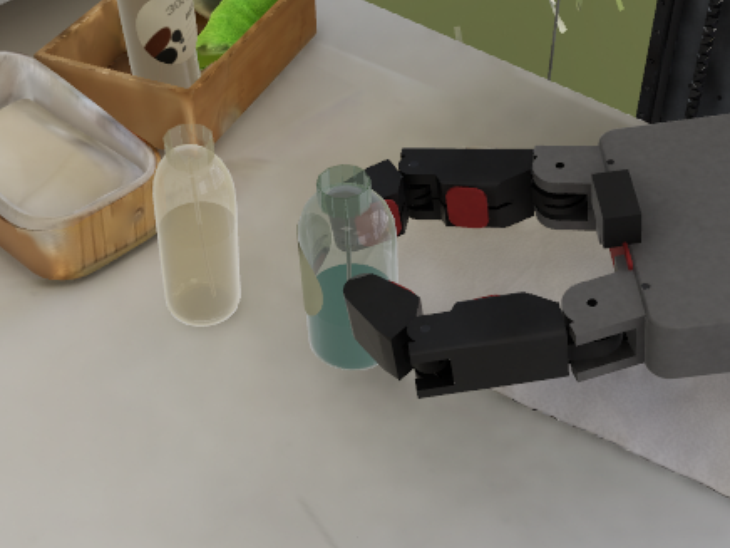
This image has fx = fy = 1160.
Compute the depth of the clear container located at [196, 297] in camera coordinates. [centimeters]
81.2 centimeters
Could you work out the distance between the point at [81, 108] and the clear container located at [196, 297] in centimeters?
22.7 centimeters
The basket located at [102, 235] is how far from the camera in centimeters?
86.2 centimeters
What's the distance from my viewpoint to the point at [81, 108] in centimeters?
93.8 centimeters
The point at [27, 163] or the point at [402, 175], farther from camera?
The point at [27, 163]
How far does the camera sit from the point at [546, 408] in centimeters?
77.6 centimeters
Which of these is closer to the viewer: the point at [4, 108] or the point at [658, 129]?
The point at [658, 129]
